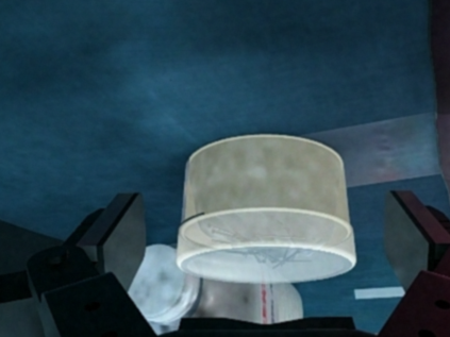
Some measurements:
To bring the jaws onto the surface at (x=255, y=288) vertically in the wrist view, the gripper should travel 7.9 cm down.
The forward distance from the fingertips along the gripper's axis to the surface at (x=190, y=306) is 4.7 cm.
The left/right gap between the gripper fingers and the surface at (x=190, y=306) measures 3.2 cm left.
For the fingers to line up with the surface at (x=255, y=288), the hand should shift 0.3 cm left.
From the hand camera's perspective, the surface at (x=190, y=306) is offset from the gripper centerline by 6.5 cm down.
